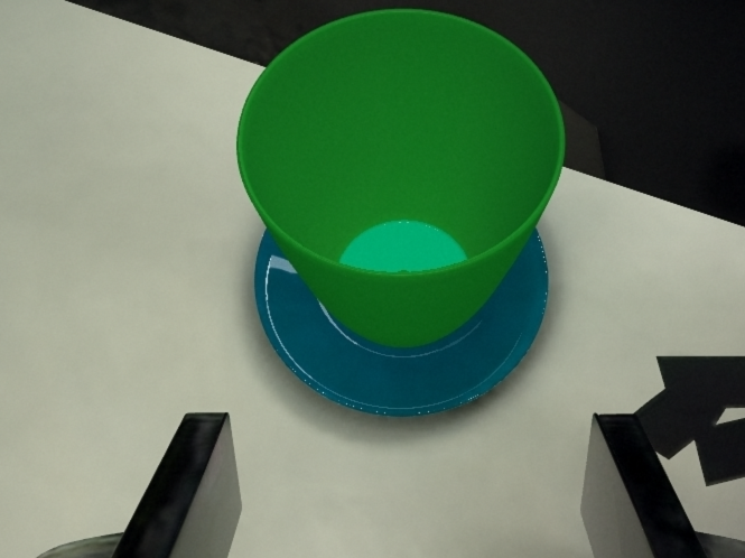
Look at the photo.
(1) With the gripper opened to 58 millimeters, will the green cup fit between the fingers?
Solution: No.
